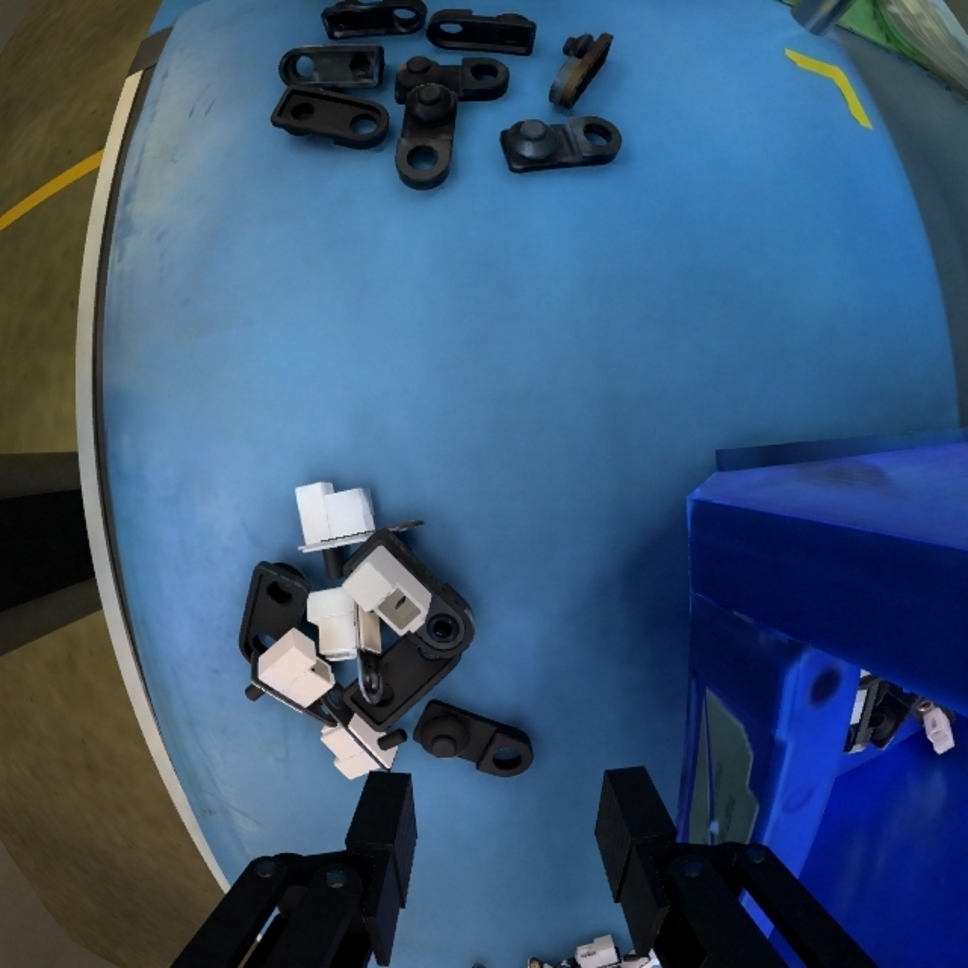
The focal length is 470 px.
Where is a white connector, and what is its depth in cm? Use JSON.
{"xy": [413, 595], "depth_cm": 13.0}
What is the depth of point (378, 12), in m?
0.131
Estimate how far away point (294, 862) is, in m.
0.052
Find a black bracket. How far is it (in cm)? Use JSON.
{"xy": [468, 741], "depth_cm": 15.6}
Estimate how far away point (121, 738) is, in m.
1.023
